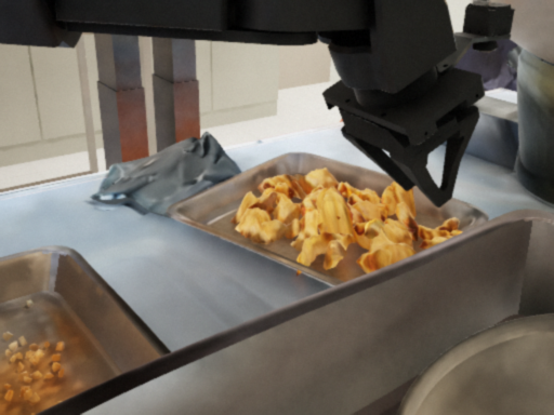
Prompt: Need depth of point (76, 414) from the camera. Reply in plain English.
Response: Its depth is about 28.8 cm.

Prompt: In terms of depth, which comes first from the camera: the dark grey cloth at (165, 170) or point (373, 79)? Reply in plain English.
Response: It looks like point (373, 79) is nearer.

Prompt: Distance of point (68, 338) relative to the dark grey cloth at (165, 170)? Reply in plain English.
Response: roughly 31.0 cm

Prompt: How far back from the lens is point (363, 196)? Reply in plain English.
Response: That's 71.3 cm.

Prompt: Point (363, 196) and point (205, 189): distance? Reply in plain English.
Response: Roughly 18.9 cm in a straight line.

Prompt: What's the range from the camera to point (205, 189)? Reply in plain English.
Response: About 70.1 cm from the camera.

